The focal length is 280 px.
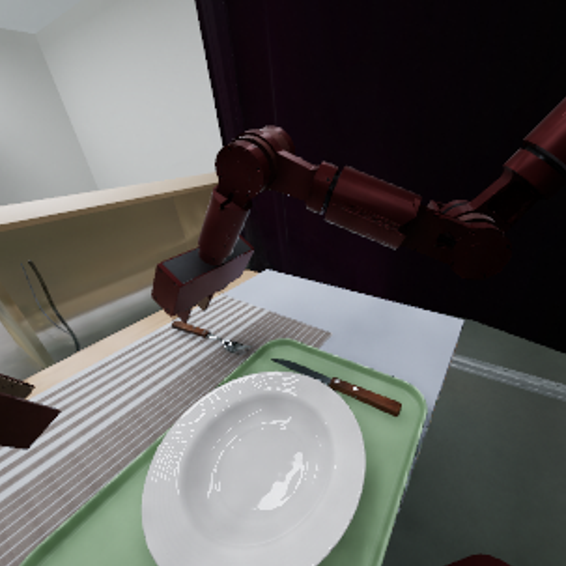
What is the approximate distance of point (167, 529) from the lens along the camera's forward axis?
0.820 feet

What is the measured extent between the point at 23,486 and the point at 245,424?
0.241 meters

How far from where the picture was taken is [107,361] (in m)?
0.528

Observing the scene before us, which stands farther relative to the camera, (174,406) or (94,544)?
(174,406)

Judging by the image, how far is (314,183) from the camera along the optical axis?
1.014 feet

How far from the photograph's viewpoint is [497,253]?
0.938 ft

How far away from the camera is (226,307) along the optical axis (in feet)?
2.090

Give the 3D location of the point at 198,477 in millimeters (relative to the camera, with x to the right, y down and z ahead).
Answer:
(-77, 198, 303)

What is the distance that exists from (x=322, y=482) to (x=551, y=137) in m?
0.418

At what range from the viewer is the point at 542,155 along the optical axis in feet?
0.876

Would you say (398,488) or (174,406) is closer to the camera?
(398,488)

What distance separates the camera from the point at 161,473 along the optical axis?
0.293 metres

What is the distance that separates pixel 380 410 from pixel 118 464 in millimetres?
314

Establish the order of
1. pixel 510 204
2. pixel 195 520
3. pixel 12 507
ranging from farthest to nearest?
pixel 12 507, pixel 510 204, pixel 195 520

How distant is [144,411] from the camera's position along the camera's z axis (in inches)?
16.35

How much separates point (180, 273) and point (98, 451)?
23.3cm

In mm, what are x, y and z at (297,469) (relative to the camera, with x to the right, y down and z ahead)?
(24, 197, 298)
